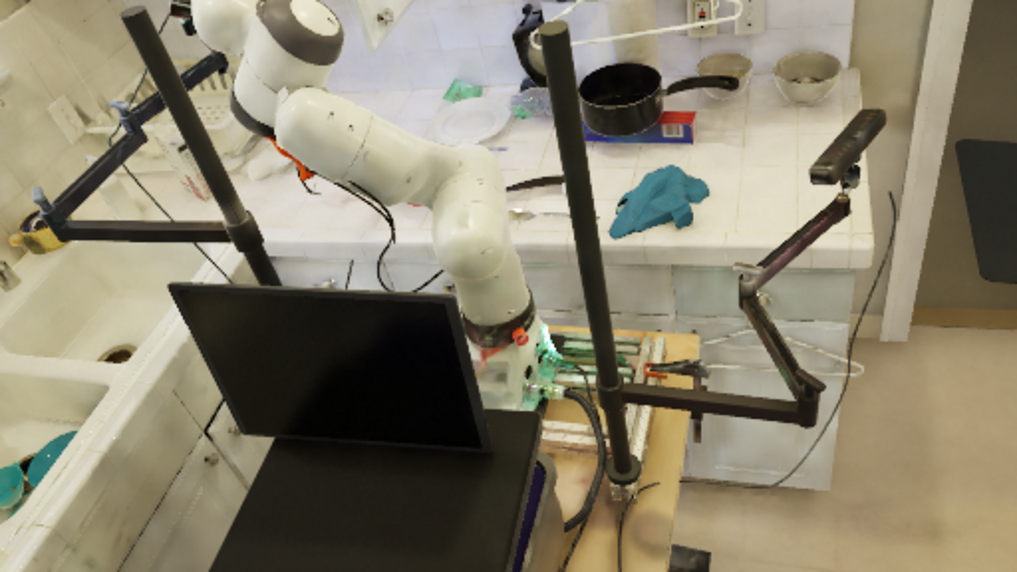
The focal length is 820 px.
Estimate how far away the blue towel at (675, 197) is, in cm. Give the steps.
Actual size ~ 19.0 cm
Opposite edges: (616, 206), (708, 192)
Size in the image = sqrt((708 - 616)**2 + (206 - 192)**2) = 93 px
Distance = focal length * actual size / size in the image = 820 * 19.0 / 93 = 167.5 cm
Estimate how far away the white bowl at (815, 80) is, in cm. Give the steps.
Actual size ~ 15.4 cm
Opposite edges: (776, 83), (842, 70)
Size in the image = sqrt((842 - 776)**2 + (83 - 70)**2) = 67 px
Distance = focal length * actual size / size in the image = 820 * 15.4 / 67 = 188.5 cm
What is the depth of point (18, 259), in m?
2.019
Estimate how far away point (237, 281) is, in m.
1.834
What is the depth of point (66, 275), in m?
2.014
